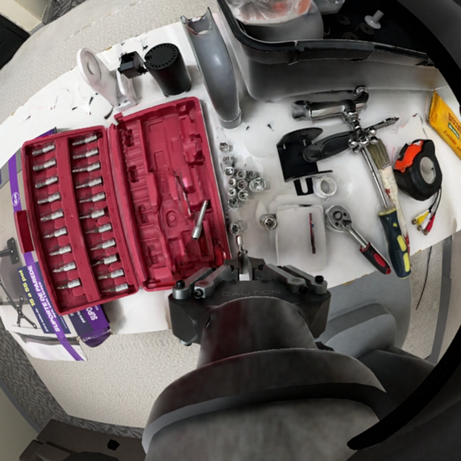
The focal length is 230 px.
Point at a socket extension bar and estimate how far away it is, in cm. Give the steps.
Position in the image: (194, 234)
Edges: (193, 239), (207, 200)
Size in the image = sqrt((207 - 193)^2 + (239 - 200)^2) = 41 px
Physical size ≈ 5.0 cm
Depth = focal length * physical size / size in the image = 230 * 5.0 / 41 = 28.0 cm
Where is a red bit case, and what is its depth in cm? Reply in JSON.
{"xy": [114, 244], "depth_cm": 26.7}
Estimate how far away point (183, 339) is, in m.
0.112
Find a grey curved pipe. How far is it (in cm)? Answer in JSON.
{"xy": [221, 82], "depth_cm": 17.7}
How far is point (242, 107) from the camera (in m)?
0.268
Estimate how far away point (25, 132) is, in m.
0.271
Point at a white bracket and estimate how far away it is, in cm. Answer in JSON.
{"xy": [87, 60], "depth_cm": 18.4}
